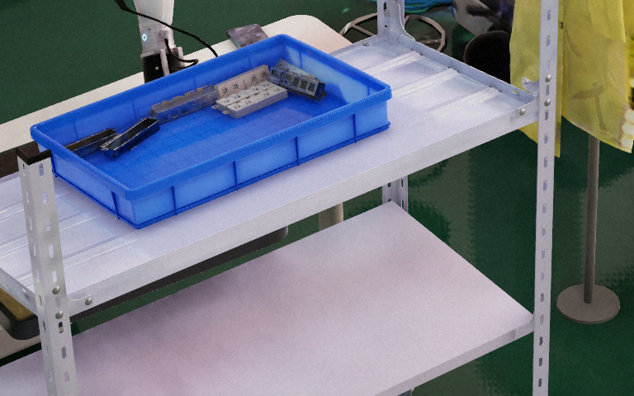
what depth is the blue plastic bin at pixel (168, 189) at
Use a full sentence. The distance from the camera to the blue plastic bin at pixel (168, 189) is 12.6 feet.
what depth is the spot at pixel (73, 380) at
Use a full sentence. The distance from the camera to the spot at pixel (73, 380) is 12.2 feet.
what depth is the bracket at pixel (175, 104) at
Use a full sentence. The distance from the camera to the bracket at pixel (175, 104) is 13.7 feet.
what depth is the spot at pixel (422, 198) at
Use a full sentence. The distance from the camera to the spot at pixel (422, 198) is 18.5 feet.
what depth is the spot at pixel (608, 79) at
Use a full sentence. The distance from the camera to the spot at pixel (608, 79) is 15.7 feet.
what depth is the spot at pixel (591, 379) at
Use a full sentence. The distance from the camera to the spot at pixel (591, 379) is 16.6 feet.
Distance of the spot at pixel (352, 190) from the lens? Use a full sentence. The spot at pixel (352, 190) is at a depth of 12.7 feet.
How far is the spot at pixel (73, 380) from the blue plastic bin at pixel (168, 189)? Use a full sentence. The 3D distance between the spot at pixel (73, 380) and the blue plastic bin at pixel (168, 189) comes to 1.2 feet.
